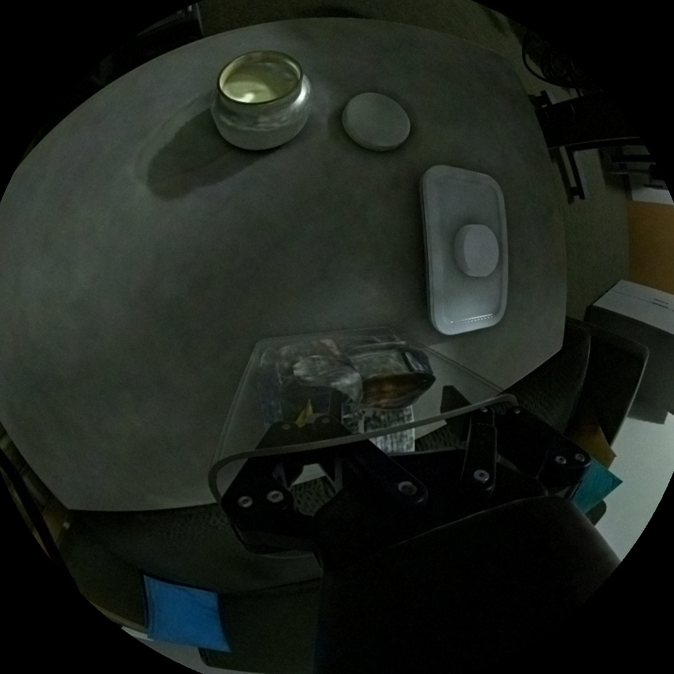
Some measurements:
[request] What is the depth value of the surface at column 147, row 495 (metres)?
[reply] 0.244 m
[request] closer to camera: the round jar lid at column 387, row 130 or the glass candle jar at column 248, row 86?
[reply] The glass candle jar
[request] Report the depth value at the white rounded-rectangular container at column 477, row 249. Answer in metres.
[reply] 0.191 m
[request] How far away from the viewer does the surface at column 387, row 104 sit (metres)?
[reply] 0.158 m
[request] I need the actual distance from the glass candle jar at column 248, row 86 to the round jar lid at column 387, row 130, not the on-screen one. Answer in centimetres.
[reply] 12.5 cm
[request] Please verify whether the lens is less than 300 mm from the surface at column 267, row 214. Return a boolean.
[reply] True
